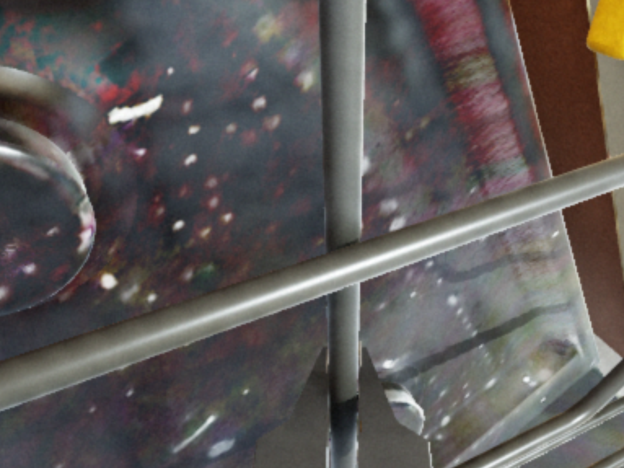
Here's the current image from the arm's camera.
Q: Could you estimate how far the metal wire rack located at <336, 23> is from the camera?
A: 7.0 centimeters
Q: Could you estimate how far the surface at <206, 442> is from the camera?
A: 30.6 centimeters
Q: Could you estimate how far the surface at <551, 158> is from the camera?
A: 38.2 centimeters
